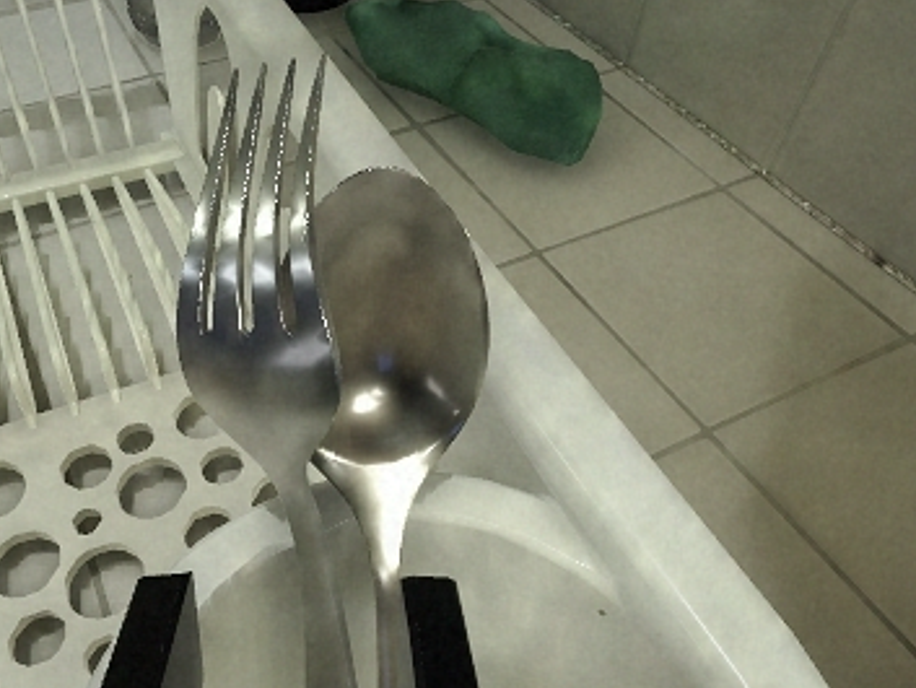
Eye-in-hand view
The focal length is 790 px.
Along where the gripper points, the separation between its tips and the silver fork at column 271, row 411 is 0.03 m.
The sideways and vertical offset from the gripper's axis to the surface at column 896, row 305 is 0.24 m right and 0.05 m down.
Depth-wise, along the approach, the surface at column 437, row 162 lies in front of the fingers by 0.32 m.
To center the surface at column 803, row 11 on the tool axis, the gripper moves 0.21 m right and 0.06 m up.
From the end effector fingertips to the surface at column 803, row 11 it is 0.37 m.
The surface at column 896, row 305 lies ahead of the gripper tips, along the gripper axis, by 0.23 m.
